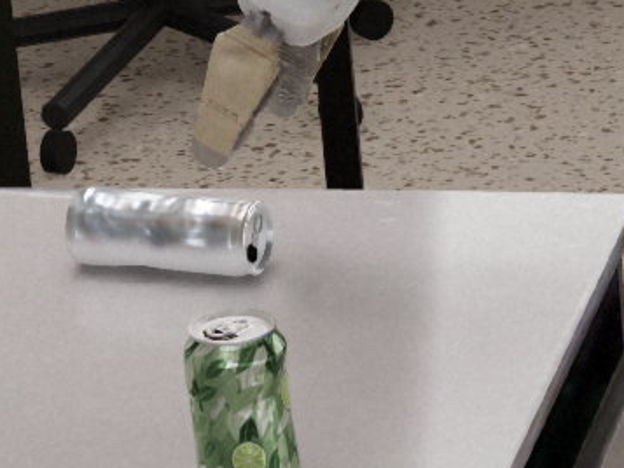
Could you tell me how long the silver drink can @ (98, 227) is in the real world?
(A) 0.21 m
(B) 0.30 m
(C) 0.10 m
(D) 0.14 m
(D)
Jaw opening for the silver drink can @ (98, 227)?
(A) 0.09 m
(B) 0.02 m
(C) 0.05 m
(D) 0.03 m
(C)
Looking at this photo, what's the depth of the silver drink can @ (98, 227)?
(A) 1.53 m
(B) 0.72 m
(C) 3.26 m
(C)
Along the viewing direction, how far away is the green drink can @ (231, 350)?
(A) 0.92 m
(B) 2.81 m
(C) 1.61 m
(B)
